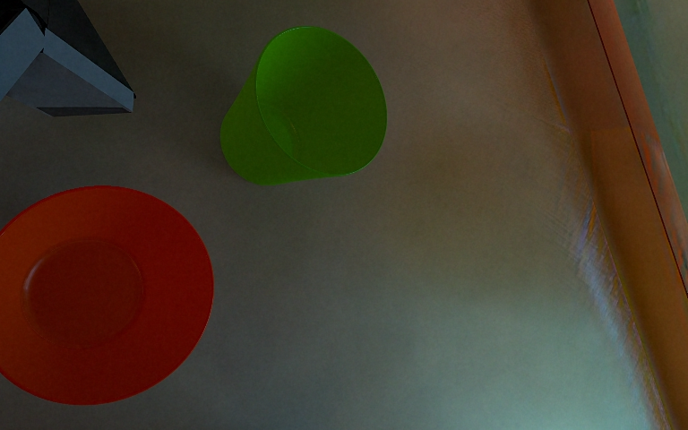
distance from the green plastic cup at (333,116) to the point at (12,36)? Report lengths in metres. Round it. Around 0.21 m.
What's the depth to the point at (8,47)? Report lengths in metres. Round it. Approximately 0.09 m.
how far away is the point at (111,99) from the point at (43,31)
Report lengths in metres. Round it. That's roughly 0.03 m.
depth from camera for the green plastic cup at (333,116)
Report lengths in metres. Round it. It's about 0.29 m away.
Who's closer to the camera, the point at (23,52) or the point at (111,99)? Should be the point at (23,52).
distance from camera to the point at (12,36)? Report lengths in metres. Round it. Roughly 0.10 m.
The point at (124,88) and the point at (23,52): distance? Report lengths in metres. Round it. 0.04 m
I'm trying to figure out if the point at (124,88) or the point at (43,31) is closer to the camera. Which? the point at (43,31)
